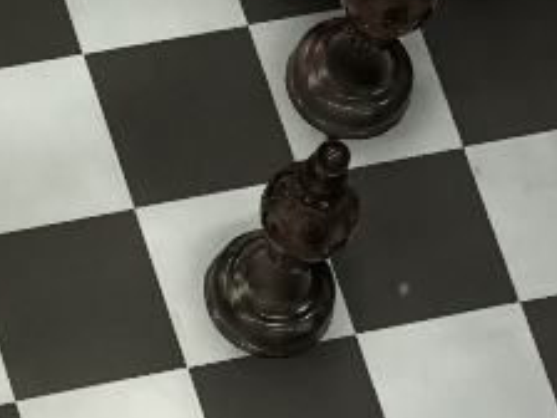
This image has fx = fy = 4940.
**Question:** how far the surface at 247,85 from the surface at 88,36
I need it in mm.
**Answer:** 37

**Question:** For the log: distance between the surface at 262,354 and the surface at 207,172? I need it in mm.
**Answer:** 46

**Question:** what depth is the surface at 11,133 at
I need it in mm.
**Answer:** 1083

